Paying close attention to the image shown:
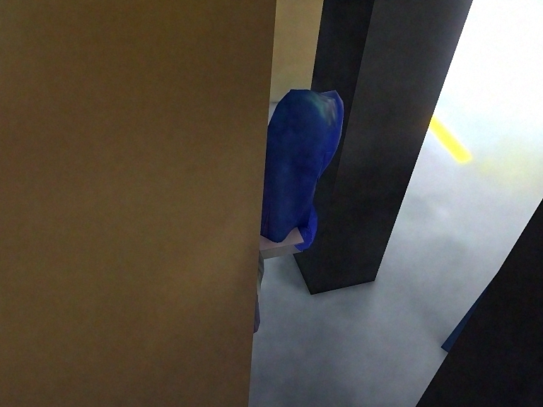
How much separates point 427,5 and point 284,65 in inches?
32.10

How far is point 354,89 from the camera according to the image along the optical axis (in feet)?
2.27

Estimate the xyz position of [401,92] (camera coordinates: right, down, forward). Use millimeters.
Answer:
(181, -155, 719)

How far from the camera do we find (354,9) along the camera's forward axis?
65.7cm

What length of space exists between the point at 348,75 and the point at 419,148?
0.19 m

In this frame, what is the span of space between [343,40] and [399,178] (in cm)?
25.9

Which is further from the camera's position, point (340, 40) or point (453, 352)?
point (340, 40)

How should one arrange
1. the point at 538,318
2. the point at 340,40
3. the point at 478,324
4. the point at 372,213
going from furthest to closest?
the point at 372,213
the point at 340,40
the point at 478,324
the point at 538,318

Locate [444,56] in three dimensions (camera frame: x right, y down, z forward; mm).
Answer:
(234, -199, 699)

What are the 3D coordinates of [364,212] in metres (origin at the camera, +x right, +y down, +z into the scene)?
(0.159, 0.015, 0.884)

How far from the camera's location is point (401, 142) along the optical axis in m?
0.79

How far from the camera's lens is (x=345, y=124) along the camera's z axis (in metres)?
0.74

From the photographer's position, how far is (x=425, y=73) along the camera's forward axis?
71.0 cm

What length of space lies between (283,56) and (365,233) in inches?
26.37

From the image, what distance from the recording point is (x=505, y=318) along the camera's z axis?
0.47 metres

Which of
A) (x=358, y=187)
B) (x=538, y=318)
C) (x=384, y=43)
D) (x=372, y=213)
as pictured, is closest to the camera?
(x=538, y=318)

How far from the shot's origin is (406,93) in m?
0.72

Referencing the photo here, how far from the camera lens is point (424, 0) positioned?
628mm

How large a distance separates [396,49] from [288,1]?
2.321 feet

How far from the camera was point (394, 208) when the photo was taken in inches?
35.49

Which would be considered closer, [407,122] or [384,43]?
[384,43]

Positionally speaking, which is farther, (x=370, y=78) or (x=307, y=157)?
(x=370, y=78)

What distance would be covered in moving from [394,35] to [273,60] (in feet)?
2.57
